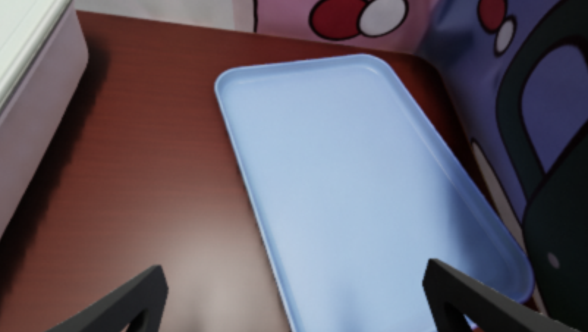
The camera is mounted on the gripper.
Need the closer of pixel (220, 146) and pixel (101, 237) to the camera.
Pixel (101, 237).
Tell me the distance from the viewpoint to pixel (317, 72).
About 353 mm.
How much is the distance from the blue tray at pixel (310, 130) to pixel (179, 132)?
About 133 mm.
